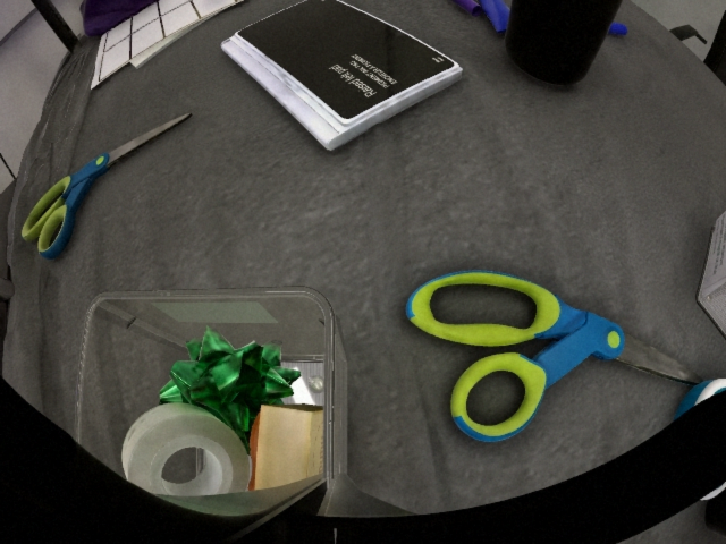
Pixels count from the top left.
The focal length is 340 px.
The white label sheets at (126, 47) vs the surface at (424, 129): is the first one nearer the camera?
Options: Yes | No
No
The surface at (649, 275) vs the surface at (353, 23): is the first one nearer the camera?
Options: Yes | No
Yes
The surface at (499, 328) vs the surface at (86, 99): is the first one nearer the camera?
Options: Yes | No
Yes
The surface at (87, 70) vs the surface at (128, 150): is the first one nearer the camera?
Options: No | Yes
No
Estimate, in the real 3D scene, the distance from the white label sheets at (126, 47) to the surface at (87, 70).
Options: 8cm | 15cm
8cm
